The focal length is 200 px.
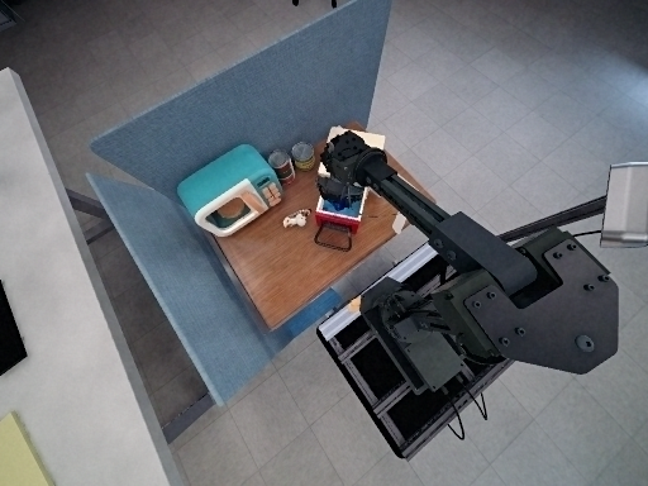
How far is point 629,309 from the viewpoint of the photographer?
1.070 meters

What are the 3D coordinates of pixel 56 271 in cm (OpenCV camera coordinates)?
(-69.2, 7.4, 51.0)

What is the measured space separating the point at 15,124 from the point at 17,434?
35.78 inches

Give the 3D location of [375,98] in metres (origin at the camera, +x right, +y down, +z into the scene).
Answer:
(0.398, -1.126, 1.534)

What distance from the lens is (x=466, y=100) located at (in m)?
1.488

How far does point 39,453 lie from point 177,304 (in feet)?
1.377

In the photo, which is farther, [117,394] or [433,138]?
[433,138]

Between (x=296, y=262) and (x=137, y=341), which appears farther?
(x=137, y=341)

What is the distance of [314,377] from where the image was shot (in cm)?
105.2

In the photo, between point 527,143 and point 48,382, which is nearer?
point 48,382

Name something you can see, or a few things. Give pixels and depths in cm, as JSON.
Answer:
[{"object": "tin can", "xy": [304, 156], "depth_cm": 57.5}, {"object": "teal toy microwave", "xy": [251, 189], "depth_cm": 47.1}]

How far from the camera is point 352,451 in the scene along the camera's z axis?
0.962 metres

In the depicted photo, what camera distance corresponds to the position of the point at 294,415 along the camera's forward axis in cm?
101.1

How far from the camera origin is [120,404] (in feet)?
1.391

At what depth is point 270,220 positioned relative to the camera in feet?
1.913

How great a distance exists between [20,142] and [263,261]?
2.909 feet

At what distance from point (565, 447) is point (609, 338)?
155.6cm

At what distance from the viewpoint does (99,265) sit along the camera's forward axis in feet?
4.179
